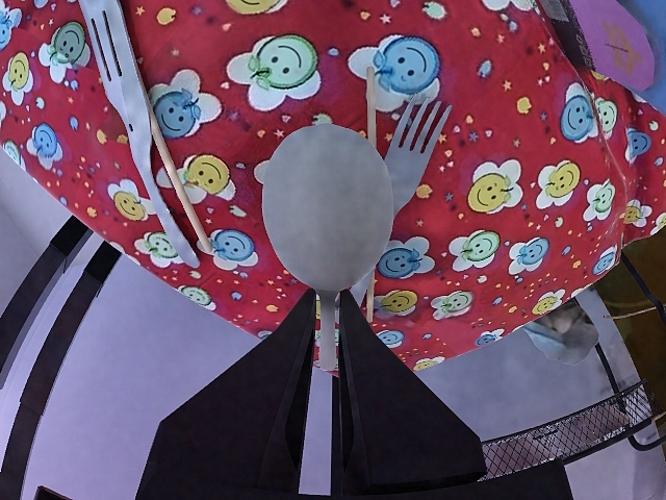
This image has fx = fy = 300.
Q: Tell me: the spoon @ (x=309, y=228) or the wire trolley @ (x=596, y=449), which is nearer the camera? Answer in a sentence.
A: The spoon is closer to the camera.
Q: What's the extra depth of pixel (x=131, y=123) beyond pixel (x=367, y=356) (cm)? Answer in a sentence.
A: Pixel (x=131, y=123) sits 5.8 centimeters further back.
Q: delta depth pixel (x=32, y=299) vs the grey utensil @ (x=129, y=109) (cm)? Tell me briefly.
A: About 20.4 centimeters.
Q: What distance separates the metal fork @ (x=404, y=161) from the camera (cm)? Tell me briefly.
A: 14.5 centimeters from the camera.
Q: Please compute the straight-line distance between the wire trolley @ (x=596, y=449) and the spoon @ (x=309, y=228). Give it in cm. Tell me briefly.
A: 40.5 centimeters or so.
